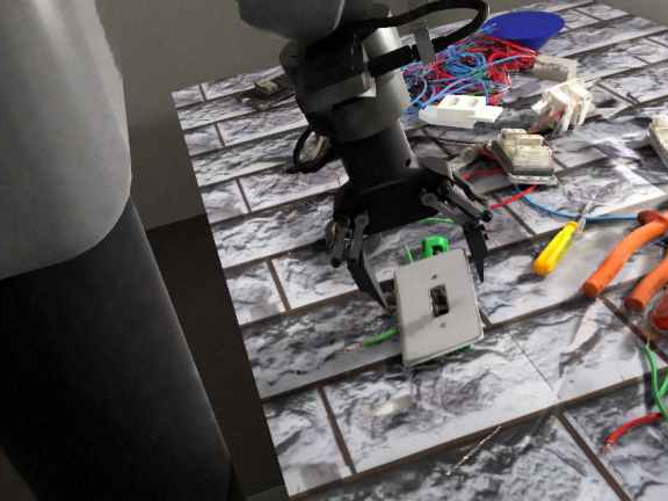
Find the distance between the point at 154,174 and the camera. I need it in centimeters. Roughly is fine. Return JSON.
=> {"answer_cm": 201}
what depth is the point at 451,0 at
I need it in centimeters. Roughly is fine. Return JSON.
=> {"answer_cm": 35}
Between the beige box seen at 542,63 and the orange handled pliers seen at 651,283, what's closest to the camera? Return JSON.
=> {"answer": "orange handled pliers"}
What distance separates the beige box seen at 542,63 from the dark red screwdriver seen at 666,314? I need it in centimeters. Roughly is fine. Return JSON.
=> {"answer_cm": 51}
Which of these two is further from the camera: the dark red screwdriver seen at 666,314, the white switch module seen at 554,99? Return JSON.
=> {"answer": "white switch module"}
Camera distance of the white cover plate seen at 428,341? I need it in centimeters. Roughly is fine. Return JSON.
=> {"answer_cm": 51}
